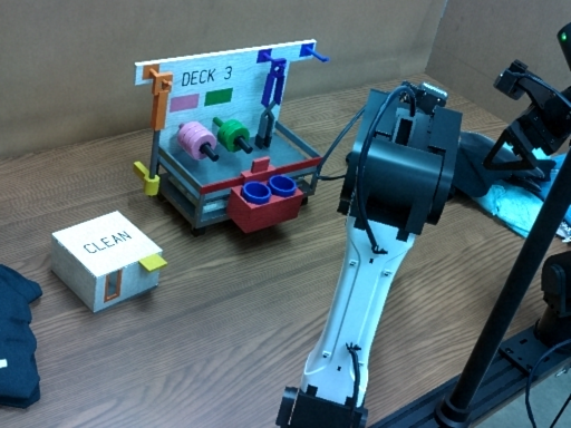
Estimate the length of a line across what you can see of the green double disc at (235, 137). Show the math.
Actual size ≈ 4.7 cm
Edges: (225, 148), (246, 127)
Apparent size = √((246 - 225)² + (148 - 127)²) = 30 px
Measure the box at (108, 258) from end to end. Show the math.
Actual size ≈ 13.6 cm
Edges: (59, 280), (150, 240)
Apparent size = √((150 - 59)² + (280 - 240)²) = 99 px
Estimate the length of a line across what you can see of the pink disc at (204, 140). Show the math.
Actual size ≈ 4.6 cm
Edges: (190, 155), (212, 133)
Apparent size = √((212 - 190)² + (155 - 133)²) = 31 px
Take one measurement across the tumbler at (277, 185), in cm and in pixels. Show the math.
Actual size ≈ 4.2 cm
Edges: (268, 183), (295, 189)
Apparent size = √((295 - 268)² + (189 - 183)²) = 28 px
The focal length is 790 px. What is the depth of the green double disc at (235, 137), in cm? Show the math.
Distance = focal length · actual size / apparent size = 790 · 4.7 / 30 = 123.8 cm
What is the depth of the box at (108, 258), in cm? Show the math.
Distance = focal length · actual size / apparent size = 790 · 13.6 / 99 = 108.5 cm
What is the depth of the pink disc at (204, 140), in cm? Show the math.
Distance = focal length · actual size / apparent size = 790 · 4.6 / 31 = 117.2 cm
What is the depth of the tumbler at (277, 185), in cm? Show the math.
Distance = focal length · actual size / apparent size = 790 · 4.2 / 28 = 118.5 cm
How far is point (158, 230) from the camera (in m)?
1.24
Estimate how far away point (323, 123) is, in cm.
163.4
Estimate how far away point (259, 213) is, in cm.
119.4
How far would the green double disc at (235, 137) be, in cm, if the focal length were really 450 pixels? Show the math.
Distance = focal length · actual size / apparent size = 450 · 4.7 / 30 = 70.5 cm
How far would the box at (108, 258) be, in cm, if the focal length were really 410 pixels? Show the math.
Distance = focal length · actual size / apparent size = 410 · 13.6 / 99 = 56.3 cm
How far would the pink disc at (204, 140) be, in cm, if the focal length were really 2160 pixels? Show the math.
Distance = focal length · actual size / apparent size = 2160 · 4.6 / 31 = 320.5 cm
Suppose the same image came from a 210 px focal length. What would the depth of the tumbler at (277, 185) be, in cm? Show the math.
Distance = focal length · actual size / apparent size = 210 · 4.2 / 28 = 31.5 cm
